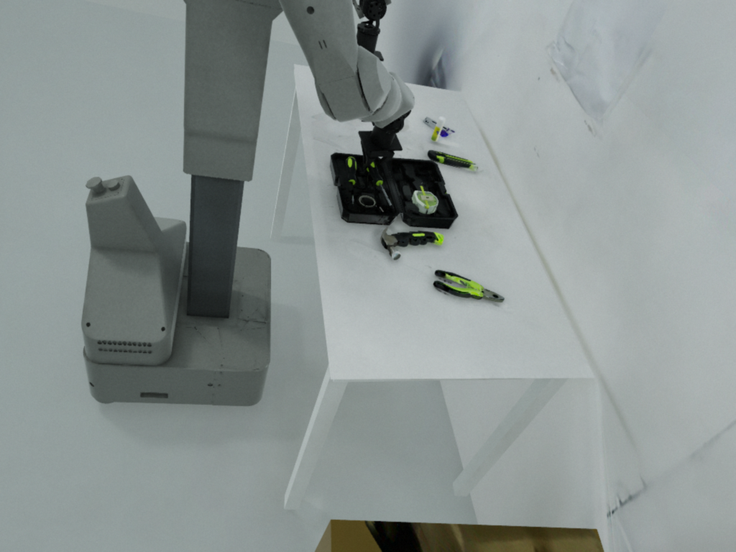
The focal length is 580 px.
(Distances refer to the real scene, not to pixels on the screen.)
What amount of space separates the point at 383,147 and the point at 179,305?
780mm

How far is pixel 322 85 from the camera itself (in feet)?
2.998

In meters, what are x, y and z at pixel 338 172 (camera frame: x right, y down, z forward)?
(-0.078, -0.269, 1.515)

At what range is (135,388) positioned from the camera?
163.6cm

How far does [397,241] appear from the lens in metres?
1.396

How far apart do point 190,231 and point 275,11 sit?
0.626 meters

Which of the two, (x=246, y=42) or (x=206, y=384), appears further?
(x=206, y=384)

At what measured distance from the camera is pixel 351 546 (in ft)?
3.272

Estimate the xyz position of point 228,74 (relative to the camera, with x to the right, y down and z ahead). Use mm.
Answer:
(-277, -400, 1152)

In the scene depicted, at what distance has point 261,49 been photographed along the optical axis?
1.124 m

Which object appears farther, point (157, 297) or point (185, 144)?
point (157, 297)

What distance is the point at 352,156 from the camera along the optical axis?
62.06 inches

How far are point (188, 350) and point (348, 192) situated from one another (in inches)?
25.32

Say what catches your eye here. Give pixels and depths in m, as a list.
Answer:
- tape measure (423,198): 1.502 m

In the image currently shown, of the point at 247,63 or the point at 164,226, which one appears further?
the point at 164,226

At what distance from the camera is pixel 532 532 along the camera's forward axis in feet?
3.587

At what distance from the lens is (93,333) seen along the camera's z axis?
147.5 cm

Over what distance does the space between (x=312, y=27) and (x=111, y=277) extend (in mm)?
958
